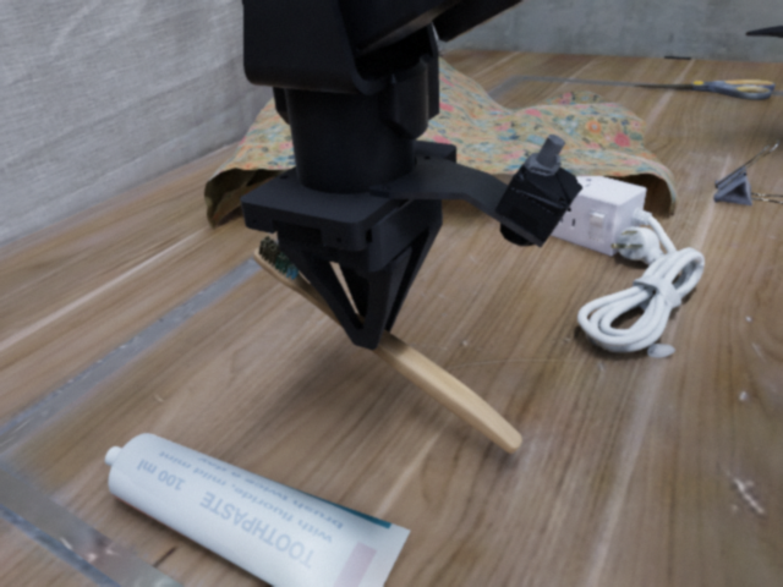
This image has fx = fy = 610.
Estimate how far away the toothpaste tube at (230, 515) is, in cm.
31.8
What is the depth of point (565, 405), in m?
0.388
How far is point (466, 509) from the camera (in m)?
0.325
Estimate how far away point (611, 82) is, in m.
1.059
